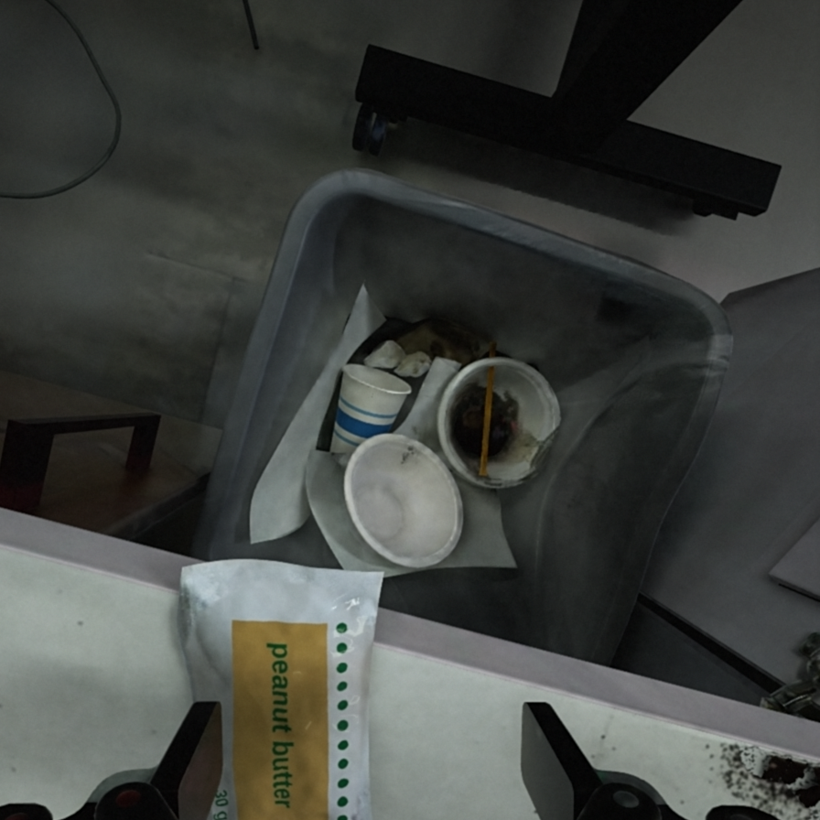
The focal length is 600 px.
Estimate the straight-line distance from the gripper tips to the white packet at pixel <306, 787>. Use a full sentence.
The distance from the fingertips to the white packet is 5.8 centimeters.
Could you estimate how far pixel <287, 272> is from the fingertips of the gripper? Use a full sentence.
The separation between the fingertips and pixel <287, 272> measures 40.8 centimeters.
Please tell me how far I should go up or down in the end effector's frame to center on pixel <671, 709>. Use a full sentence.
The TCP, moving up or down in the end effector's frame to center on pixel <671, 709>, needs to go 2.4 centimeters down.
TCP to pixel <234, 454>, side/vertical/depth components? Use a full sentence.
My fingers reach pixel <234, 454> once I move 10.5 centimeters to the left, 4.6 centimeters up and 35.4 centimeters forward.
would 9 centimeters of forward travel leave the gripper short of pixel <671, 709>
No.
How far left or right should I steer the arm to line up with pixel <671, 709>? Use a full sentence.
Seen from the wrist camera, pixel <671, 709> is offset from the fingertips by 11.3 centimeters to the right.
